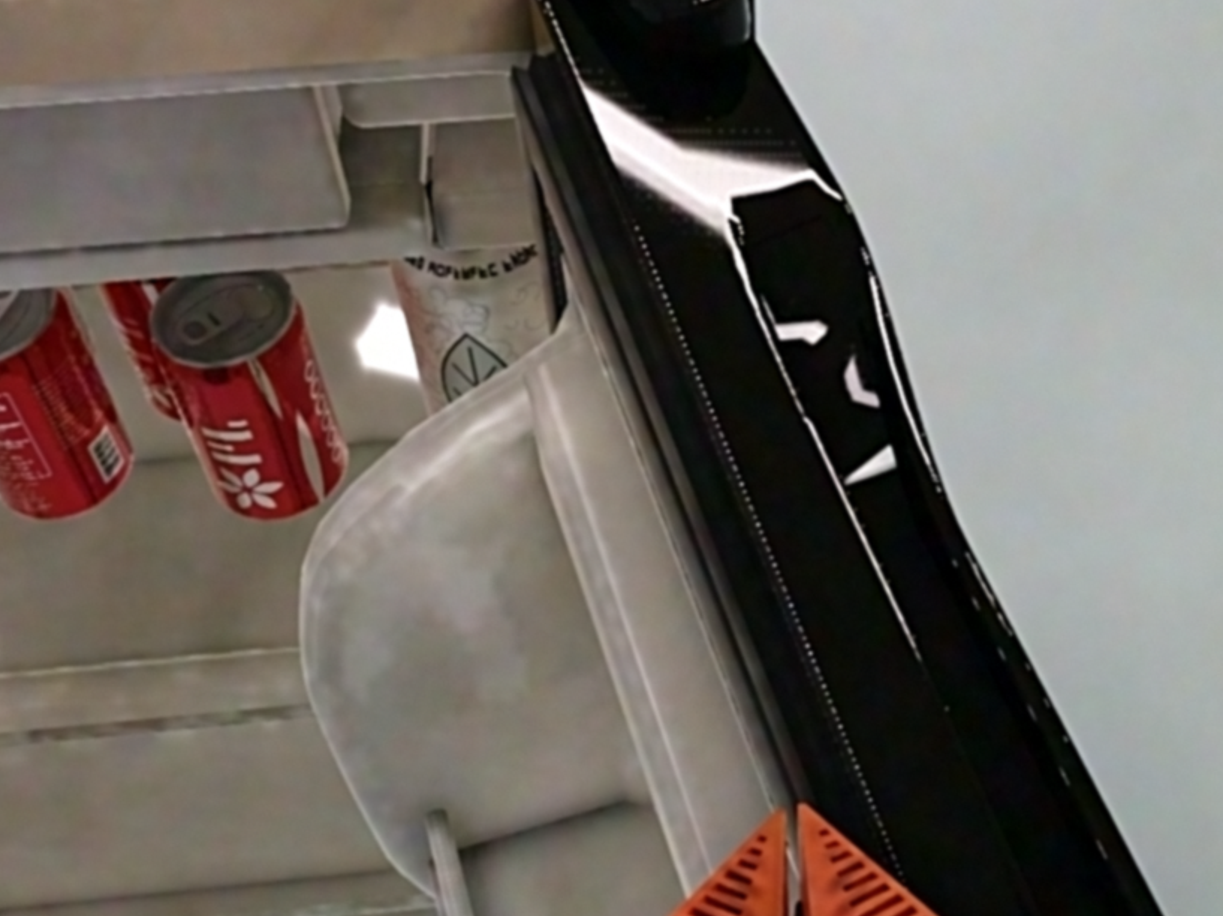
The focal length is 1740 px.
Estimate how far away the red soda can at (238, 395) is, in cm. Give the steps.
Actual size ≈ 5.4 cm
Opposite edges: (181, 414), (321, 368)
Apparent size = √((321 - 181)² + (414 - 368)²) = 147 px
Distance = focal length × actual size / apparent size = 1740 × 5.4 / 147 = 63.9 cm
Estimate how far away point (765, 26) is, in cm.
156.9
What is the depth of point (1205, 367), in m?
1.311
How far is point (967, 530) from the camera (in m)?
1.213
